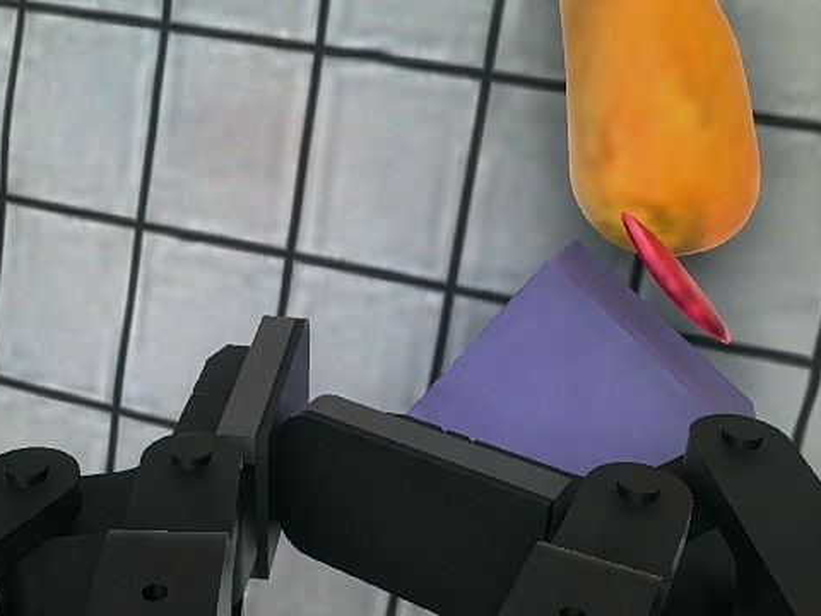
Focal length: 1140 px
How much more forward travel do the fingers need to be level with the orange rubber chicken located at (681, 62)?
around 1.4 in
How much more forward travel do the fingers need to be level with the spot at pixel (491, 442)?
around 0.9 in
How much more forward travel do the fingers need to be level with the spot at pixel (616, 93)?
around 1.5 in
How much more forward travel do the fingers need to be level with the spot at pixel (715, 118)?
around 1.4 in
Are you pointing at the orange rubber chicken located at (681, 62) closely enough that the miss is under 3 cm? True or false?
false
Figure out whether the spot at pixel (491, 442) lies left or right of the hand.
right
